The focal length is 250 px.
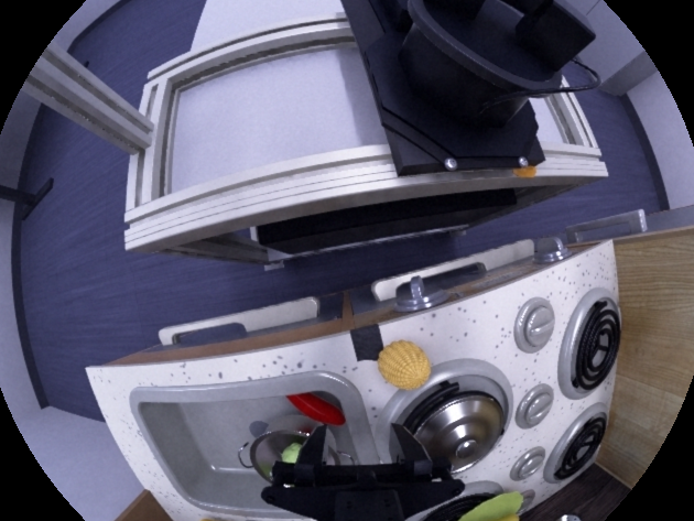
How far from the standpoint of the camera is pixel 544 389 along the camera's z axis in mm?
181

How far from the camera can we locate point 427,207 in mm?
358

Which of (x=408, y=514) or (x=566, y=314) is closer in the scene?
(x=408, y=514)

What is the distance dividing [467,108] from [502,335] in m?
0.187

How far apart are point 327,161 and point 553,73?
0.602 ft

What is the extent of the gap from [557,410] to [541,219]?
0.836 meters

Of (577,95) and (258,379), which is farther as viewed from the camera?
(577,95)

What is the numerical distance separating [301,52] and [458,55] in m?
0.216

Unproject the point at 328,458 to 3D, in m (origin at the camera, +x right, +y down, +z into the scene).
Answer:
(-0.021, 0.238, 0.238)

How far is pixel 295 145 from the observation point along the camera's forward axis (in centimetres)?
21.9

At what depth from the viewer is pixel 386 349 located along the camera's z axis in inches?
7.18

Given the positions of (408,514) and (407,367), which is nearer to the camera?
(408,514)

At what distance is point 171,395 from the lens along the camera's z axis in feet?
0.589

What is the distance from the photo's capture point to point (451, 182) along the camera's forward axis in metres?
0.186

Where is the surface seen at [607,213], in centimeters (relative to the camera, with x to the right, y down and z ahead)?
(131.8, -24.0, 77.5)

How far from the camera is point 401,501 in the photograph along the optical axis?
82 mm

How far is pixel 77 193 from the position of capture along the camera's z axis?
760 mm
